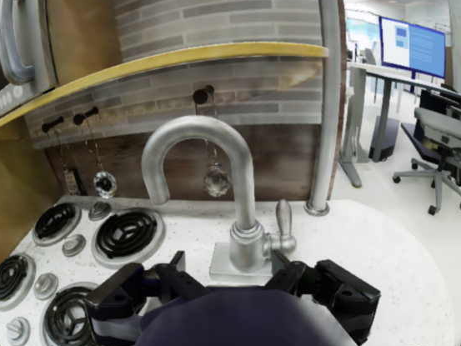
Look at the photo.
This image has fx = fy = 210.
tool tip to the tap lever ... 0.096 meters
gripper-closest of the surface at x=147, y=136 and the surface at x=250, y=140 ... The surface at x=250, y=140
the surface at x=223, y=268 depth ... 0.238 meters
the surface at x=223, y=268 horizontal offset from tool tip ... Left 0.004 meters
